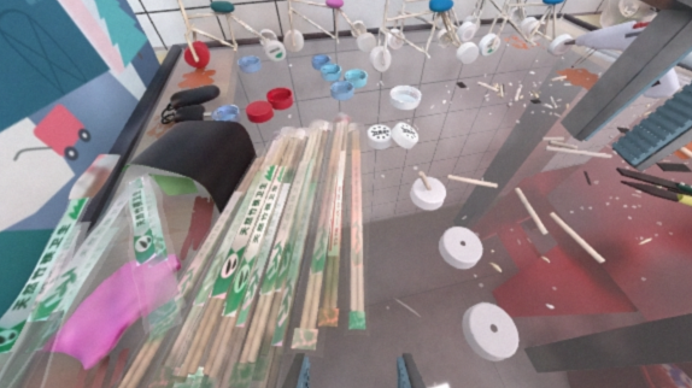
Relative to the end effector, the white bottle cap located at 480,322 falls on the right.
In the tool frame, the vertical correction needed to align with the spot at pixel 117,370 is 11 mm down.
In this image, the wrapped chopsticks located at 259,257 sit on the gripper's left.
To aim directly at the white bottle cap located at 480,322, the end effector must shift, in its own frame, up.
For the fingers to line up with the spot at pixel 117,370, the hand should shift 141 mm left.
